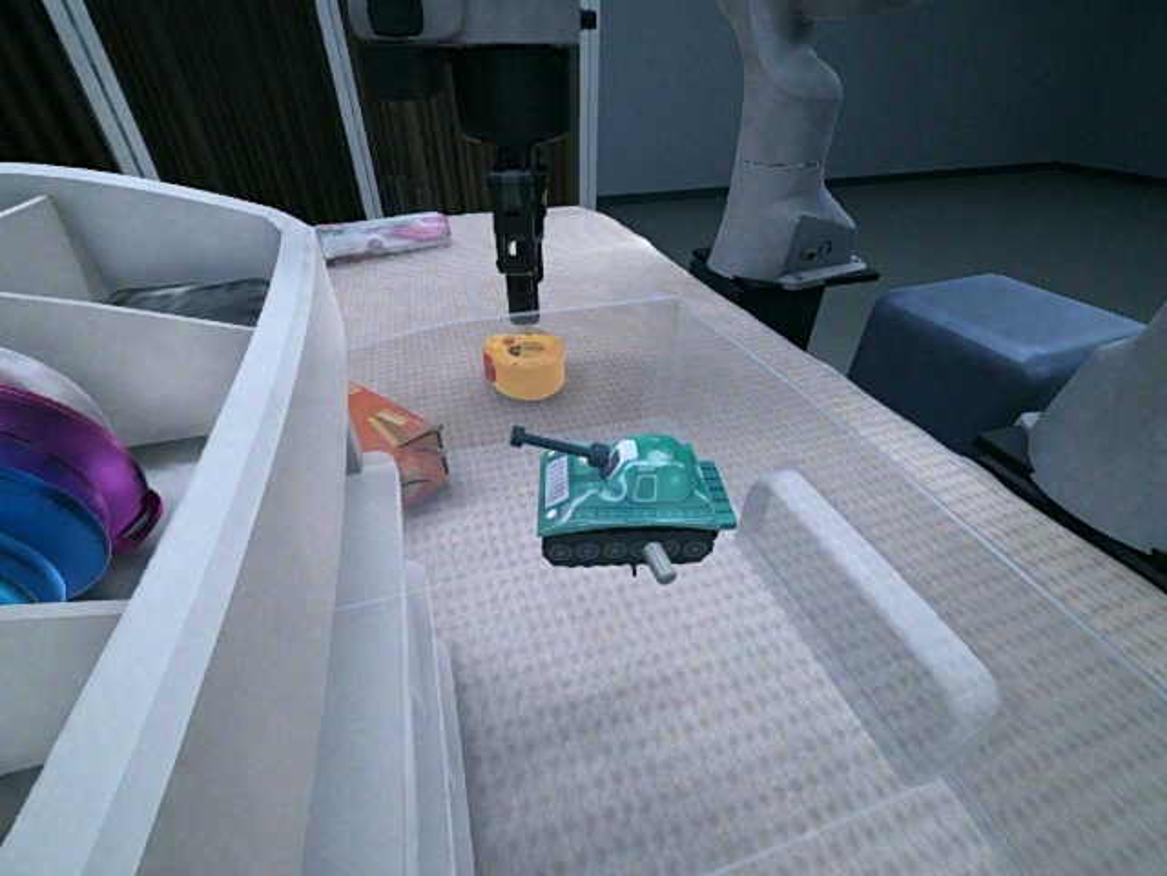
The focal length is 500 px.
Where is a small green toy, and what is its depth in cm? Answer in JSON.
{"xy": [673, 499], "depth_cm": 13.2}
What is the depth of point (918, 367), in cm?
57.0
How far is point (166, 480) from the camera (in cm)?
8.7
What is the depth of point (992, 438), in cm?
39.8
